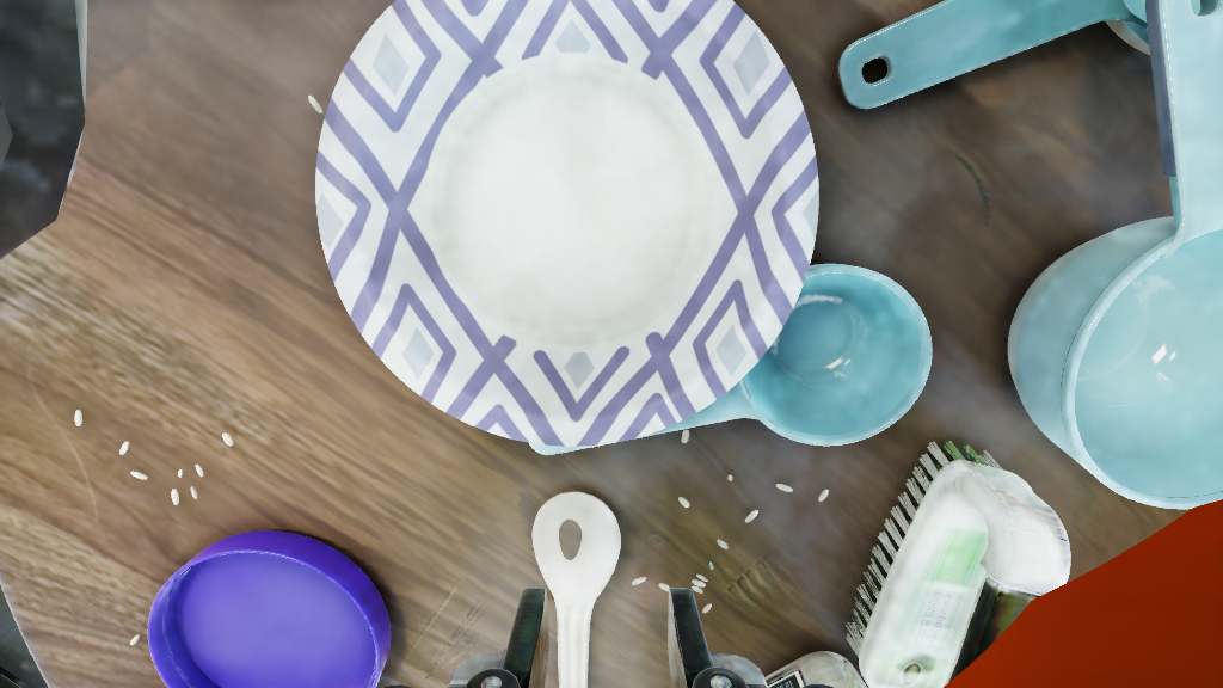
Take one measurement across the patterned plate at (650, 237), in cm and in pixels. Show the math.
Physical size ≈ 15.2 cm
Edge pixels: (317, 223), (818, 223)
Apparent size = 818 - 317 = 501 px
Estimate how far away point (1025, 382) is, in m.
0.207
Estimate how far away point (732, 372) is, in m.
0.202
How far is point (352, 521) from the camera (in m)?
0.255
